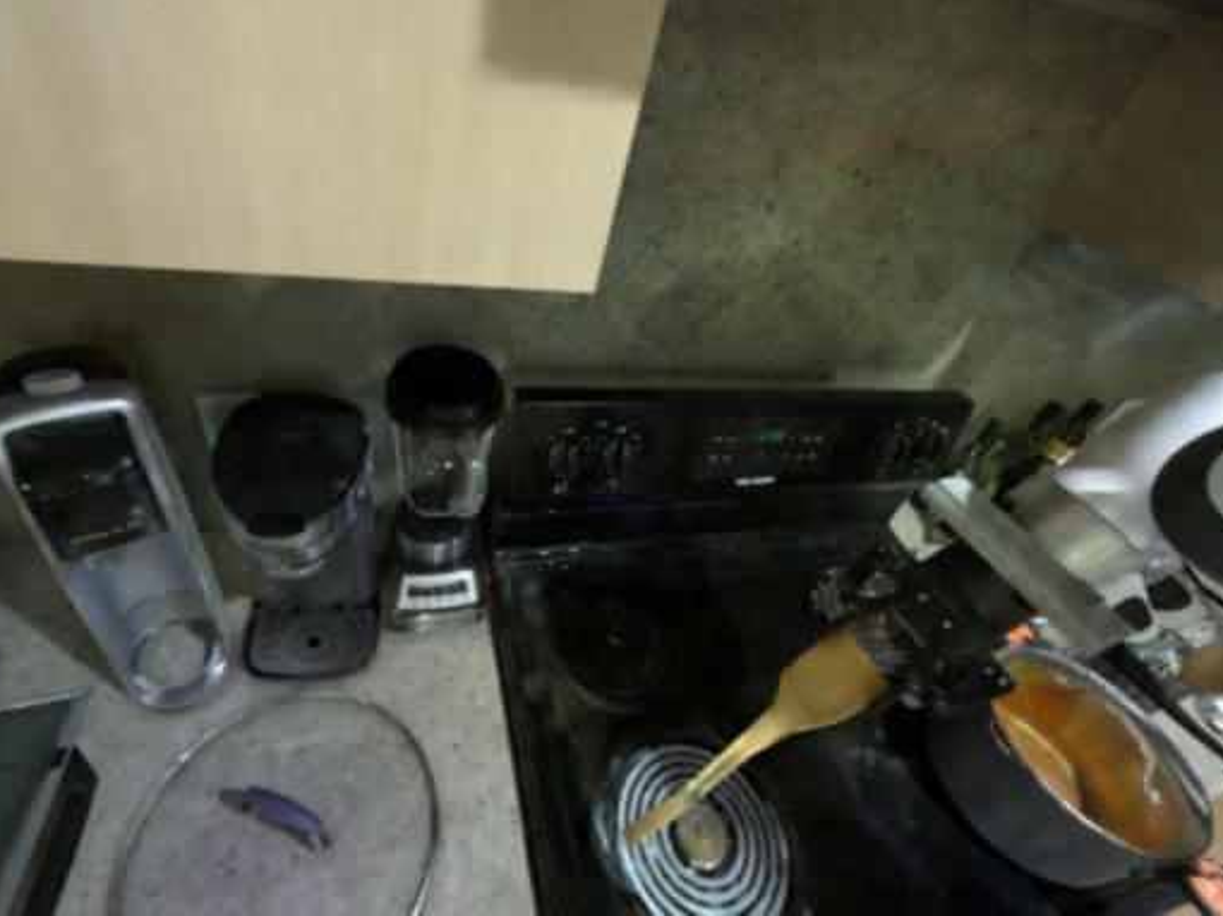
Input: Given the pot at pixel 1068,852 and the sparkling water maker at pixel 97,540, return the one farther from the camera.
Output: The pot.
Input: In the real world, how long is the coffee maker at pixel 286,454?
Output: 37.1 cm.
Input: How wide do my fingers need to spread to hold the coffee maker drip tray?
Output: 8.9 cm.
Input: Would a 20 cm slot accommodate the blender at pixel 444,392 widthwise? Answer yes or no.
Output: Yes.
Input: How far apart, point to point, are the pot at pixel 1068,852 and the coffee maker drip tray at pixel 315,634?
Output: 89.8 cm.
